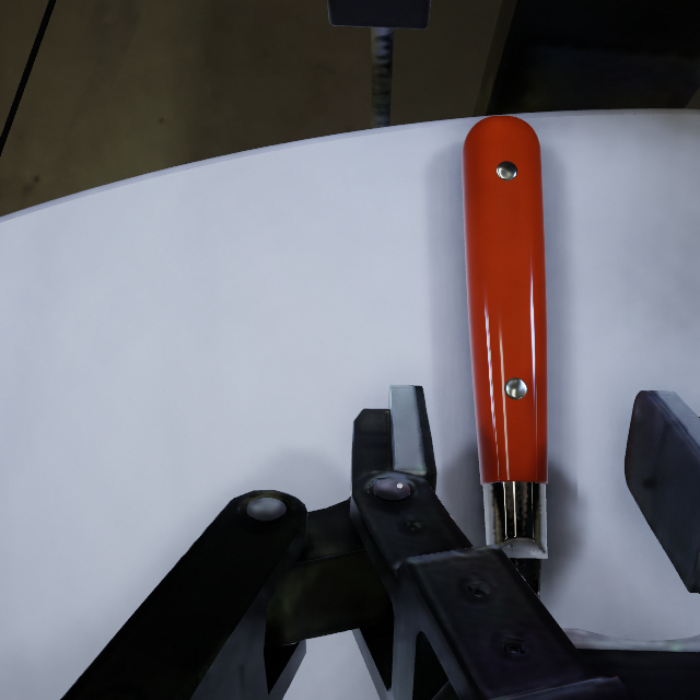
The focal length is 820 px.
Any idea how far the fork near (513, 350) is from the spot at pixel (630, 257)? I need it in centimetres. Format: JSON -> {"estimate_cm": 4.3}
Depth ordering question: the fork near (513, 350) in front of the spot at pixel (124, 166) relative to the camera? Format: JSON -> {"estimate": true}
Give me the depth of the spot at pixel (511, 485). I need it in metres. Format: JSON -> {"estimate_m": 0.169}
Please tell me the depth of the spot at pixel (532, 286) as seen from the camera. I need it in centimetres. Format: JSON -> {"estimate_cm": 18.0}
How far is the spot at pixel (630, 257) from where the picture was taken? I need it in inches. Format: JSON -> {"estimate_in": 7.7}
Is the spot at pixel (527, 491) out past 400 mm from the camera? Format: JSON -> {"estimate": false}
